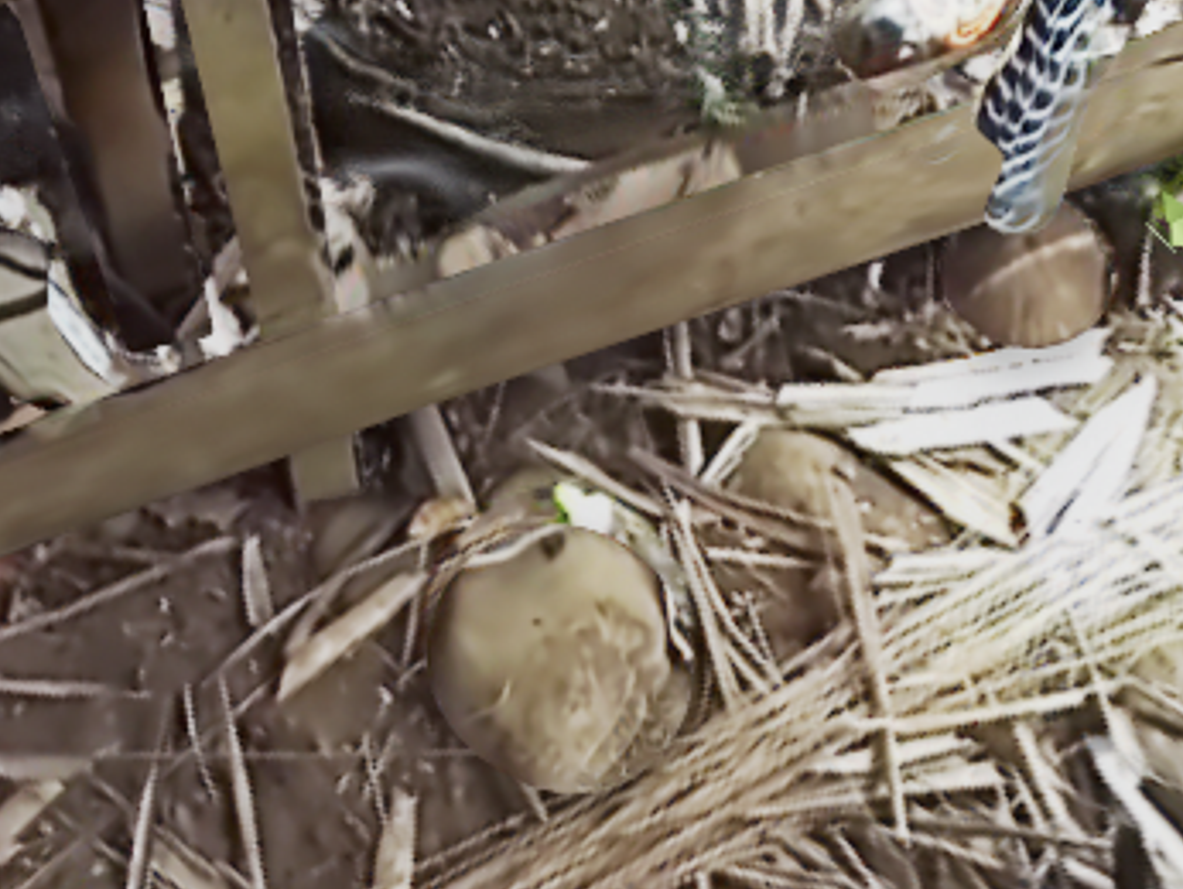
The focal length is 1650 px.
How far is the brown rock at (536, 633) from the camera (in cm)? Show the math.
Real size ≈ 17.5 cm
Endpoints: (465, 562), (658, 755)
Size in pixels = √((658 - 465)² + (755 - 562)²) = 273 px
Depth = focal length × real size / size in pixels = 1650 × 17.5 / 273 = 105.8 cm
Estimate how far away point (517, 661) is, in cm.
98.6
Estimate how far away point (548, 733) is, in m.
0.96
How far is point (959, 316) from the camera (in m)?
1.16
